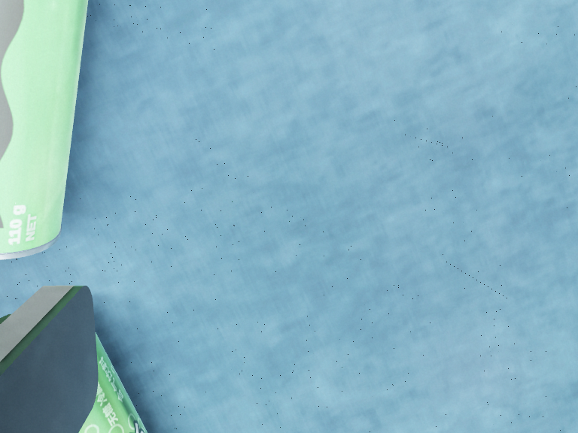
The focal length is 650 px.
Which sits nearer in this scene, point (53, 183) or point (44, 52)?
point (44, 52)

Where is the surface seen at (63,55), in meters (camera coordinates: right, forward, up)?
(-0.087, 0.250, 0.062)

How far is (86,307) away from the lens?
107 millimetres

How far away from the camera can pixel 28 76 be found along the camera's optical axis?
0.240m

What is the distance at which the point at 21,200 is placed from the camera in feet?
0.848

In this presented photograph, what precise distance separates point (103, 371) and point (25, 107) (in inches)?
5.30

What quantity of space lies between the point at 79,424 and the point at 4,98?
171mm

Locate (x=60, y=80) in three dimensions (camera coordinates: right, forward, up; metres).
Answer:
(-0.089, 0.253, 0.053)

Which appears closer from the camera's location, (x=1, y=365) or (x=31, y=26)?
(x=1, y=365)

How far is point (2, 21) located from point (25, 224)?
81mm

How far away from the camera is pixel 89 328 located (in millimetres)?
109

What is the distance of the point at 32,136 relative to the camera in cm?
25.1

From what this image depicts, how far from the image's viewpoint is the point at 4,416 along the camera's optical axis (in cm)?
7.6

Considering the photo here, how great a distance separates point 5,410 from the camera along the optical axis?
7.7 centimetres

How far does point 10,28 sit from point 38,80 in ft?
0.070

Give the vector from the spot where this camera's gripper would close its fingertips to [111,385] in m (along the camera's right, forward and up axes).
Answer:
(-0.095, 0.198, -0.063)

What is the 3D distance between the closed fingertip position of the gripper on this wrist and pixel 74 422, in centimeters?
4.7

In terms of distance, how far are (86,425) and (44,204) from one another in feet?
0.353

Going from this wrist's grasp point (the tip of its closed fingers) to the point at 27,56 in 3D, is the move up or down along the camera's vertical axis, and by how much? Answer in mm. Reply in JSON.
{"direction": "up", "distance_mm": 79}

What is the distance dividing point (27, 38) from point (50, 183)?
0.061 meters

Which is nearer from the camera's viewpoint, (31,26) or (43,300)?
(43,300)

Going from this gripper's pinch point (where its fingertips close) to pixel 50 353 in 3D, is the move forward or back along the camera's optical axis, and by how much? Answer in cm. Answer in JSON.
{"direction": "back", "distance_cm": 2.7}

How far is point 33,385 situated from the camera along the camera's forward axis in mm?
85

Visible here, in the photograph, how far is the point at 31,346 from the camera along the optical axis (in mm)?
84

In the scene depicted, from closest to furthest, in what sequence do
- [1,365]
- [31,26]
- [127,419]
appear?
[1,365], [31,26], [127,419]

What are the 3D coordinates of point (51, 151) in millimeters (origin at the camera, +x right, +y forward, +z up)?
(-96, 262, 26)

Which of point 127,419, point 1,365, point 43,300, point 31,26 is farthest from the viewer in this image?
point 127,419
